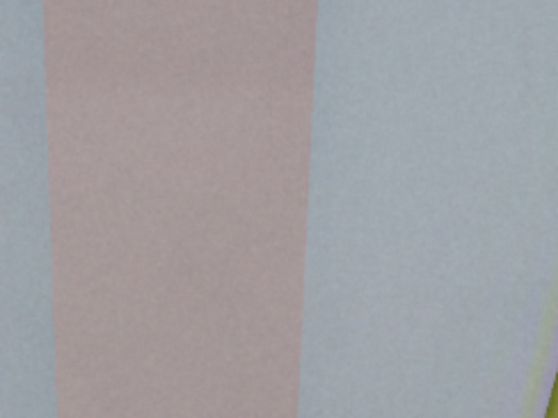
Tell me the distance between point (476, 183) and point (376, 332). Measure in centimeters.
2.4 cm
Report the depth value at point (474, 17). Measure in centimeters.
11.5 cm
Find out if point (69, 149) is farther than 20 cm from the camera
No
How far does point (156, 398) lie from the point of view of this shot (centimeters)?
8.4 cm
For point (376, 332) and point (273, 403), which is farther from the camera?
Point (376, 332)
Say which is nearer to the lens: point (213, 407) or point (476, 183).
Point (213, 407)
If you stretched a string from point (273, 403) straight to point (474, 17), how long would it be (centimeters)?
5.2 cm
